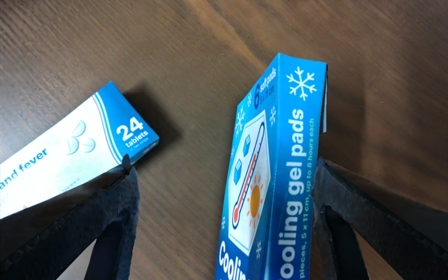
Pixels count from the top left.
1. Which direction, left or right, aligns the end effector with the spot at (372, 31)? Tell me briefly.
For the spot at (372, 31), it's right.
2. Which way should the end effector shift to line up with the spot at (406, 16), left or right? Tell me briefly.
My answer: right.
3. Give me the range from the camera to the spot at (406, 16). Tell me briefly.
Around 11.0 inches.
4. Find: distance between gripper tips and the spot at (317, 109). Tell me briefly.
I estimate 2.8 inches.
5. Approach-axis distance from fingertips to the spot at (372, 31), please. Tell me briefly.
That'd be 7.9 inches.
